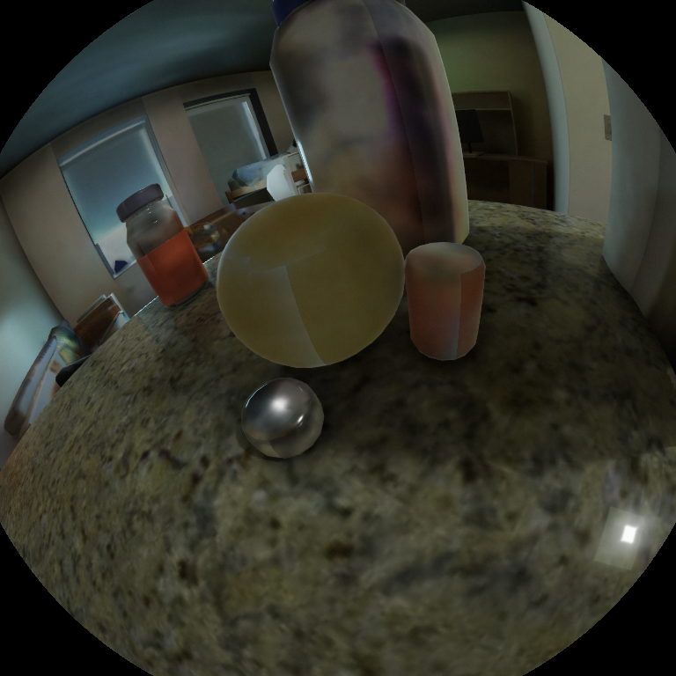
In the comparison between the small bottle at <173, 282> and the small metallic sphere at <295, 425>, the closer to the camera is the small metallic sphere.
In the comparison between the small reddish cylinder at <438, 295> and the spot at pixel <419, 194>, the closer to the camera is the small reddish cylinder at <438, 295>.
In the comparison between the spot at pixel <503, 235> and the spot at pixel <310, 393>, the closer to the camera is the spot at pixel <310, 393>.
In the comparison between the spot at pixel <410, 76> and the spot at pixel <116, 463>, the closer to the camera is the spot at pixel <410, 76>.
In the comparison between the spot at pixel <363, 137> and the spot at pixel <307, 256>, the closer to the camera is the spot at pixel <307, 256>.
The direct distance between the small bottle at <173, 282> and the small reddish cylinder at <438, 295> works out to 20.2 cm.
